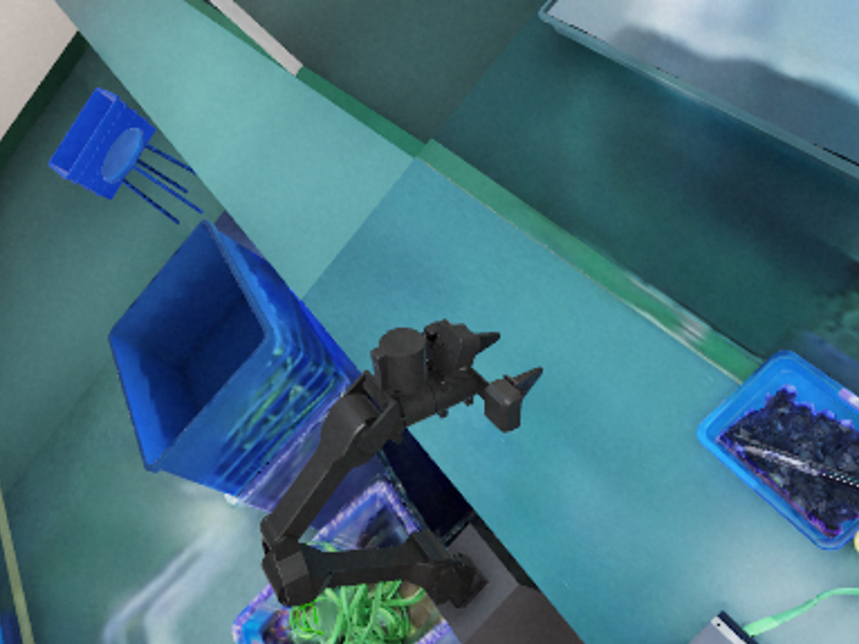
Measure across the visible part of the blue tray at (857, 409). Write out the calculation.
Actual size ≈ 17.7 cm
Edges: (767, 500), (858, 397)
Apparent size = sqrt((858 - 767)^2 + (500 - 397)^2) = 137 px
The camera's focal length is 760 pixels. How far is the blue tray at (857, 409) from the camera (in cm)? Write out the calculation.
Depth = focal length * actual size / apparent size = 760 * 17.7 / 137 = 98.2 cm
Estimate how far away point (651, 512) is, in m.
1.126
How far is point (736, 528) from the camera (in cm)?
104.4
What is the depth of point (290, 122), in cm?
225.2
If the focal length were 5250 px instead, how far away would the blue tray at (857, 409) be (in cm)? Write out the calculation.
Depth = focal length * actual size / apparent size = 5250 * 17.7 / 137 = 678.3 cm
